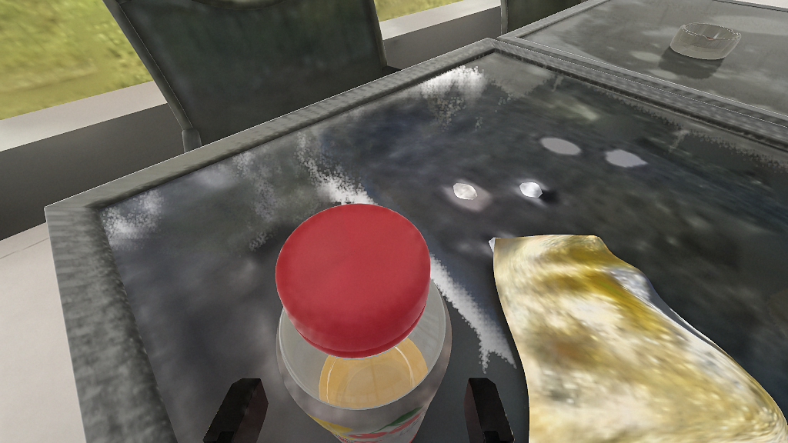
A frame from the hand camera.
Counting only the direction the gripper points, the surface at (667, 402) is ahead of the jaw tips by 5.1cm.
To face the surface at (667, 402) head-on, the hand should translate 18.6cm right and 9.4cm down.
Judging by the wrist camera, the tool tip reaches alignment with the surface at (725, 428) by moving down.
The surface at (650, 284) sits 27.9cm from the gripper's fingertips.
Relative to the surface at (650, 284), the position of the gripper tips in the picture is lower.
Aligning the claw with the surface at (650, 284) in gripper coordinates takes 23.2cm right and 7.0cm down.
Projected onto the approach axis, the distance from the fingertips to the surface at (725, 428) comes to 3.7cm.
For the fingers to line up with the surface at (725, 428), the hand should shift 21.1cm right.
